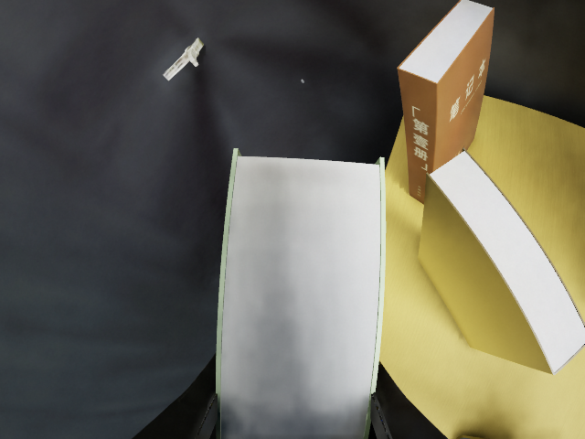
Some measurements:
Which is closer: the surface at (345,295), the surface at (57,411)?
the surface at (345,295)
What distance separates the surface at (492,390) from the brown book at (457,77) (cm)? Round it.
approx. 41 cm
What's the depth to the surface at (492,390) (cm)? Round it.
approx. 29 cm
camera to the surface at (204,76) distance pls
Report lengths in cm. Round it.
approx. 58 cm
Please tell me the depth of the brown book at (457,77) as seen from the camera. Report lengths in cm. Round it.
approx. 22 cm
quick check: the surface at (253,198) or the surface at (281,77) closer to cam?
the surface at (253,198)
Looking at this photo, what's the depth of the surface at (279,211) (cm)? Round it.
approx. 7 cm
